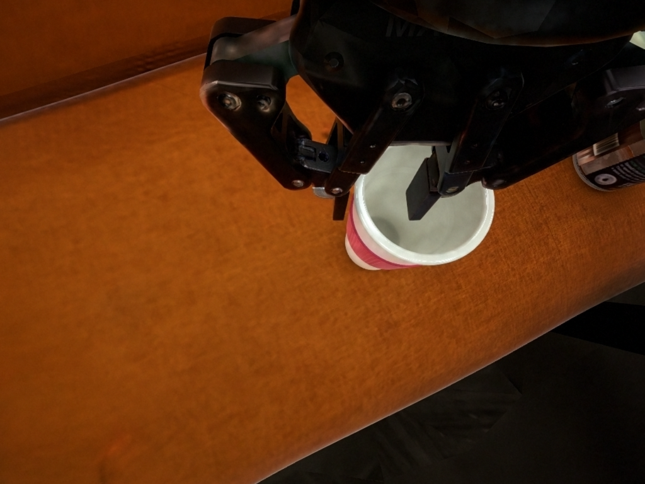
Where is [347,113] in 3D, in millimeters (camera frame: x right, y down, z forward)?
(8, -41, 81)

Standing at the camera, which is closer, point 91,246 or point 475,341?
point 91,246

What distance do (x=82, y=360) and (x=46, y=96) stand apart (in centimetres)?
33.2

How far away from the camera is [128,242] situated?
0.982ft

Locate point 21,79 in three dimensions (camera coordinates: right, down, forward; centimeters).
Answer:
(-34.7, -18.7, 29.4)

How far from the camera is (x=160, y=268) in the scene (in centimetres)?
29.7

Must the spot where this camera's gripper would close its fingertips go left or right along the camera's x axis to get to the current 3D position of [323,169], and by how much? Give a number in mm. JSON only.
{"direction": "left", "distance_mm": 35}

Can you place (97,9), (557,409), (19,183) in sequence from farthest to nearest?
(557,409) > (19,183) > (97,9)

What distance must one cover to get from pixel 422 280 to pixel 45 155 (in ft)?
1.591

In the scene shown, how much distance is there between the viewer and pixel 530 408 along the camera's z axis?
75.4 centimetres

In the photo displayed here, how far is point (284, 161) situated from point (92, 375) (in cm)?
33.6

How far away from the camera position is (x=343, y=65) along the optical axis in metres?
0.066

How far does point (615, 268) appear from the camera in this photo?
0.359 metres

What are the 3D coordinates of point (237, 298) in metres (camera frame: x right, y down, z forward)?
(-0.099, 0.066, 0.297)

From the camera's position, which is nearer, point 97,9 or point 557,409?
point 97,9

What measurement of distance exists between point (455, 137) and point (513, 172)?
1.63 inches

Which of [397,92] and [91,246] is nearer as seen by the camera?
[397,92]

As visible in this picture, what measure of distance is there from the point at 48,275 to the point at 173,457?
0.243m

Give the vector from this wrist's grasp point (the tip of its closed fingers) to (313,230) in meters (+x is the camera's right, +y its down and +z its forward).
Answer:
(-0.046, 0.009, 0.146)

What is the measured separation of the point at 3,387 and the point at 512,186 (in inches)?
24.63

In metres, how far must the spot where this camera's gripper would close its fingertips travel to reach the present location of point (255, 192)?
0.194

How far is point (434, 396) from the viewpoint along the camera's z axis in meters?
0.736

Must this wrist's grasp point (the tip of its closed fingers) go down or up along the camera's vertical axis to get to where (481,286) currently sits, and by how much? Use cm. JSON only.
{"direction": "down", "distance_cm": 8.0}

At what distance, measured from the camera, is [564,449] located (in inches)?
29.50

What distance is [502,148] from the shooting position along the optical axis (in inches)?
4.80

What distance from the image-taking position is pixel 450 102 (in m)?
0.077

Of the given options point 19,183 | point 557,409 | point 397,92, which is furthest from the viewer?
point 557,409
